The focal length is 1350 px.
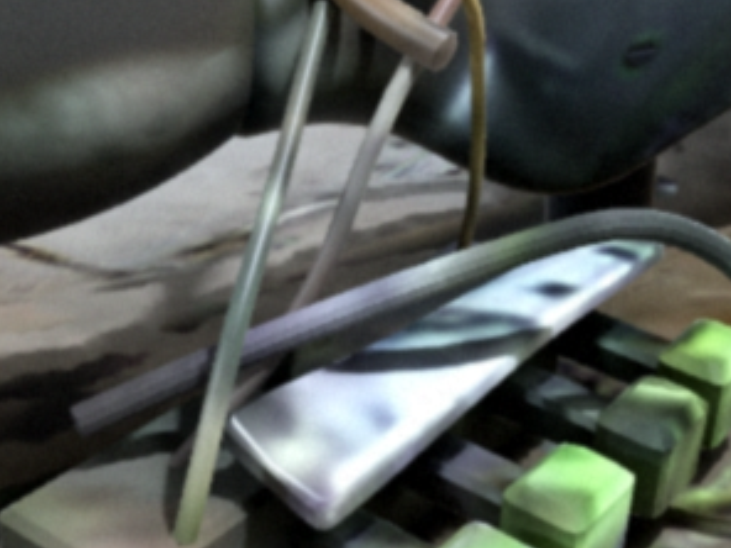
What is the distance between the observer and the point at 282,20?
5.83 inches

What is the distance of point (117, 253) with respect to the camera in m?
0.24

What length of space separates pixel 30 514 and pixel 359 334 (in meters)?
0.04

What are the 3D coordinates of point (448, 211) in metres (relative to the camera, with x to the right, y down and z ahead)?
(0.015, -0.012, 0.249)

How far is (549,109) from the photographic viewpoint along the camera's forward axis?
0.633 feet

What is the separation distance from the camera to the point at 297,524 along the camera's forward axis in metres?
0.14

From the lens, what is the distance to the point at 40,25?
0.14m

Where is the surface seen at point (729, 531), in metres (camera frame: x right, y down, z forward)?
(0.044, 0.031, 0.161)

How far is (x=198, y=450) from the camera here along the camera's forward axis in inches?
5.01

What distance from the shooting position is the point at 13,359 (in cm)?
20.8

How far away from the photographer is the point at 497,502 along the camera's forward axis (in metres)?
0.15

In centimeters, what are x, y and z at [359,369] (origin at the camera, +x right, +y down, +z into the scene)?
(0.0, 1.0, 14.4)

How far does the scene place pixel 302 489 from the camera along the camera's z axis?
0.13 m
